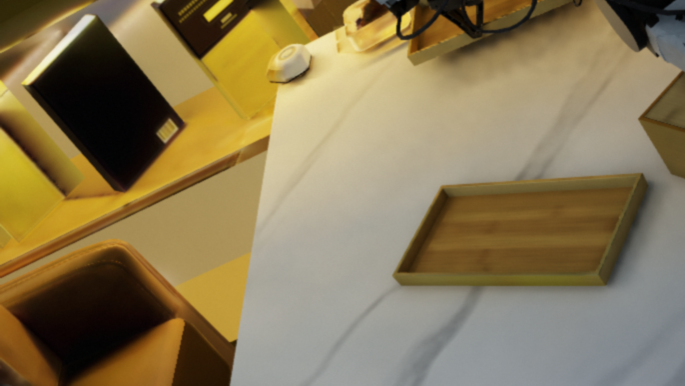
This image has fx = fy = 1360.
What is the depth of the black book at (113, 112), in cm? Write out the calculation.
Actual size ≈ 26.6 cm
Edge pixels: (56, 46), (153, 157)
Size in the image = √((153 - 56)² + (157 - 46)²) = 147 px
Depth = focal length · actual size / size in the image = 1360 · 26.6 / 147 = 246.1 cm
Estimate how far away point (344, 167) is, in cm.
181.7
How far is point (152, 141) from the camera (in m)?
2.41
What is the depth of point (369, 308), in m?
1.56
